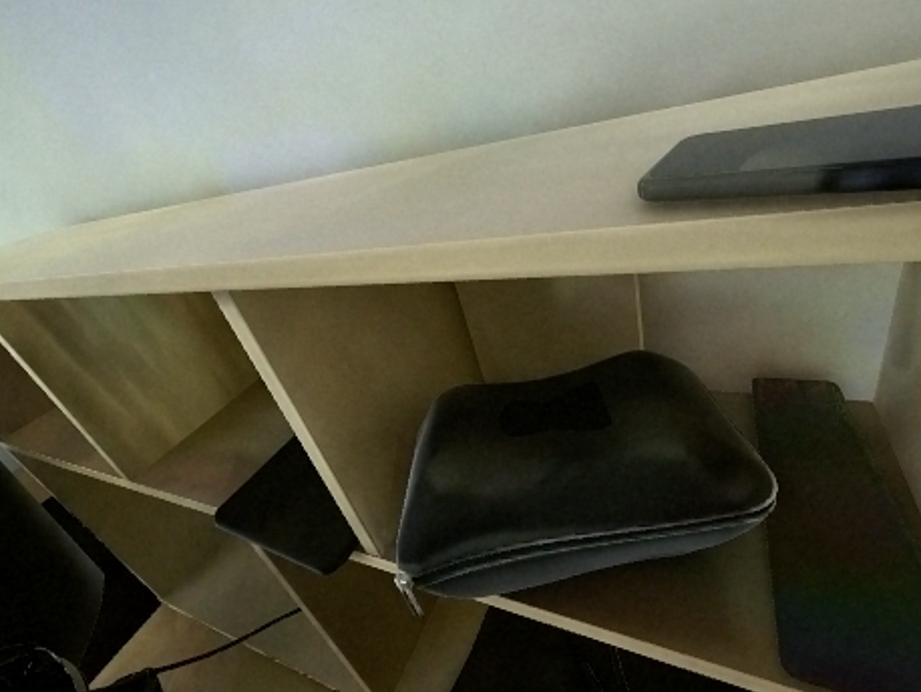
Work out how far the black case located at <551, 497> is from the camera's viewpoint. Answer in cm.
26.9

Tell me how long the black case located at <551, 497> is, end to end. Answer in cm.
21.9

